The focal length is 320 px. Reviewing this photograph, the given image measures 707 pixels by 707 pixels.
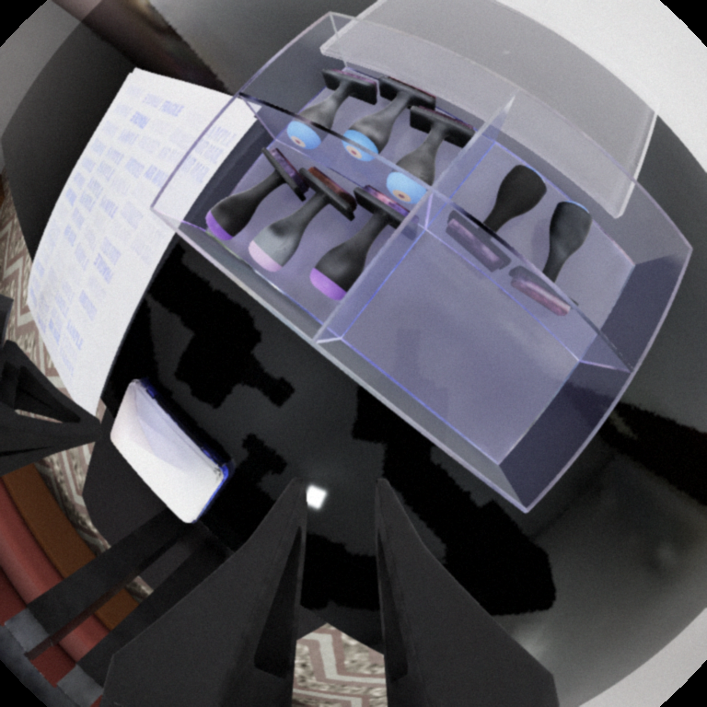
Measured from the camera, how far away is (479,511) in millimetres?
172

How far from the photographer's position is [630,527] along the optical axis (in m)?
0.152

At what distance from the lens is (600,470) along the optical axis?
0.156 m

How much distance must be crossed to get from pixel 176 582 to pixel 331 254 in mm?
536

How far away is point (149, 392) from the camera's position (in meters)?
0.196

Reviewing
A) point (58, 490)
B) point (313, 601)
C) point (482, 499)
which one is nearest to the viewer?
point (482, 499)

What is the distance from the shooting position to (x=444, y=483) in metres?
0.174

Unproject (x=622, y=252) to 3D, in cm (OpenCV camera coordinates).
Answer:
(16.6, -6.2, 14.3)

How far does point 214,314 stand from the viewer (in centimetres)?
19.1

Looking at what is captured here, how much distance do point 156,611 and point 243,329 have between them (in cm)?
45.8

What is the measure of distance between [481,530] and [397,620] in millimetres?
132

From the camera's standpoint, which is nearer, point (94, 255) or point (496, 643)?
point (496, 643)

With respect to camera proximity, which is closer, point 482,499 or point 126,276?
point 482,499

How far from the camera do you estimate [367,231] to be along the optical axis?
15.4 centimetres

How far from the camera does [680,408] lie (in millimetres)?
142

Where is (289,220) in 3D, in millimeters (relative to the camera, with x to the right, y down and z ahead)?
(-34, -70, 158)

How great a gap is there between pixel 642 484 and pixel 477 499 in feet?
0.434
